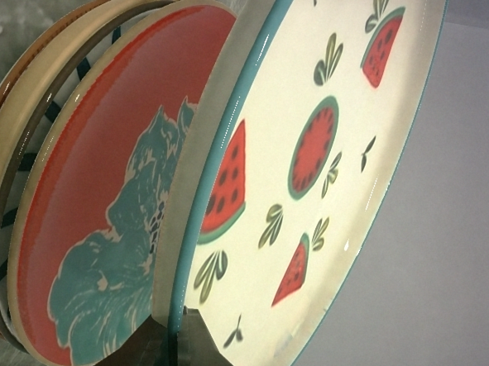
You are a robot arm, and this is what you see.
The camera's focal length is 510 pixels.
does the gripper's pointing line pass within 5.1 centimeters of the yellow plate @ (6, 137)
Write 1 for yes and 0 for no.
0
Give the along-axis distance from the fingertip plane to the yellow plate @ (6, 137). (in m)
0.072
